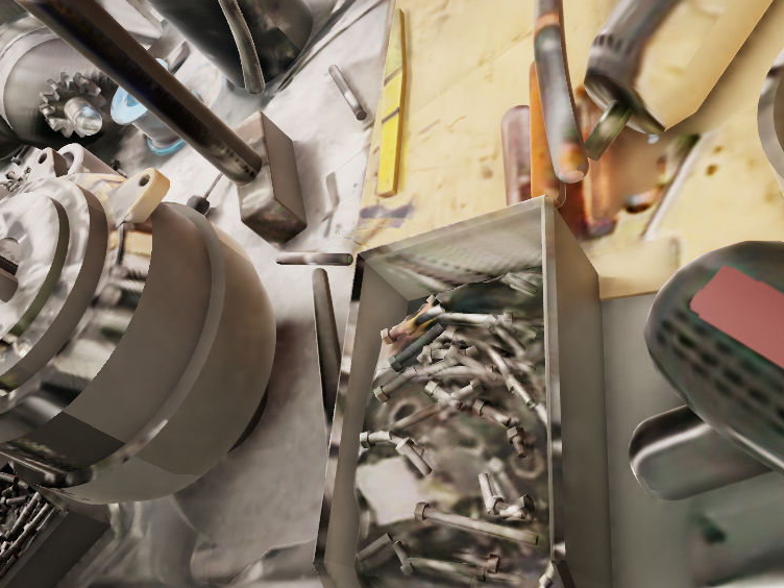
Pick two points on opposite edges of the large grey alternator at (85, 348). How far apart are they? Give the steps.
Physical size ≈ 15.6 cm
Edge pixels: (83, 173), (88, 503)
Size in the image = sqrt((88 - 83)^2 + (503 - 173)^2) = 330 px
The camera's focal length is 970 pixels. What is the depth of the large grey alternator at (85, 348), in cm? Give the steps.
Distance = focal length * physical size / size in the image = 970 * 15.6 / 330 = 45.9 cm
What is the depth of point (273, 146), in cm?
59.5
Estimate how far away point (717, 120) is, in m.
0.452
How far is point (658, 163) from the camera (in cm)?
46.0
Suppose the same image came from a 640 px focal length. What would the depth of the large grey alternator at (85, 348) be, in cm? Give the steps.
Distance = focal length * physical size / size in the image = 640 * 15.6 / 330 = 30.3 cm
